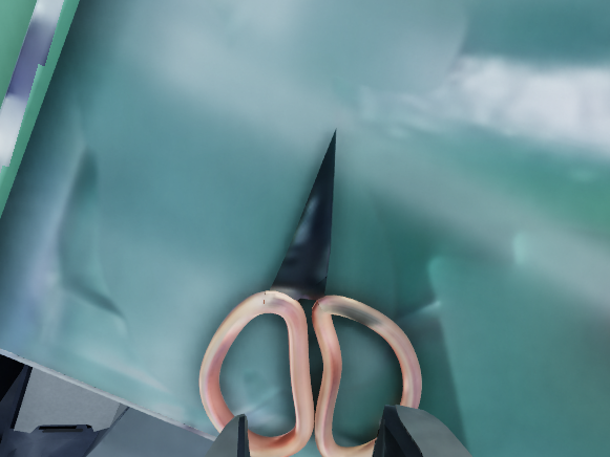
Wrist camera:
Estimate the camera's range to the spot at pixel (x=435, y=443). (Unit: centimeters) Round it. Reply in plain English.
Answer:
The camera is separated from the spot at pixel (x=435, y=443) by 7 centimetres.
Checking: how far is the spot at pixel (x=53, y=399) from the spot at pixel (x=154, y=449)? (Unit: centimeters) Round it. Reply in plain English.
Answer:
Taking depth into account, the spot at pixel (x=53, y=399) and the spot at pixel (x=154, y=449) are 59 centimetres apart.
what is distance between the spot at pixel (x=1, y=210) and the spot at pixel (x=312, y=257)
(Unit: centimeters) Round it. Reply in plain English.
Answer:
Going straight from the spot at pixel (x=1, y=210) to the spot at pixel (x=312, y=257) covers 10 centimetres.
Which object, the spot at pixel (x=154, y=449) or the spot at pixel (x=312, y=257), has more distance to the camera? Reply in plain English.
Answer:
In terms of distance to the camera, between the spot at pixel (x=154, y=449) and the spot at pixel (x=312, y=257) the larger belongs to the spot at pixel (x=154, y=449).
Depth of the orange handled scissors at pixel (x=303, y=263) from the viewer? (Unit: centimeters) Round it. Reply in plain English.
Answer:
From the viewpoint of this photo, the orange handled scissors at pixel (x=303, y=263) is 14 centimetres away.
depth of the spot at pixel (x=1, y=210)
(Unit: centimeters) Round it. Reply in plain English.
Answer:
The distance from the camera to the spot at pixel (x=1, y=210) is 12 centimetres.
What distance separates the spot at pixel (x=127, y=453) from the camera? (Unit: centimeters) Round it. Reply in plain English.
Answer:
The spot at pixel (x=127, y=453) appears at a camera distance of 109 centimetres.
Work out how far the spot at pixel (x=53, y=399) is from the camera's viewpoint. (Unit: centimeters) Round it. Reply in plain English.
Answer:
The distance between the lens and the spot at pixel (x=53, y=399) is 62 centimetres.
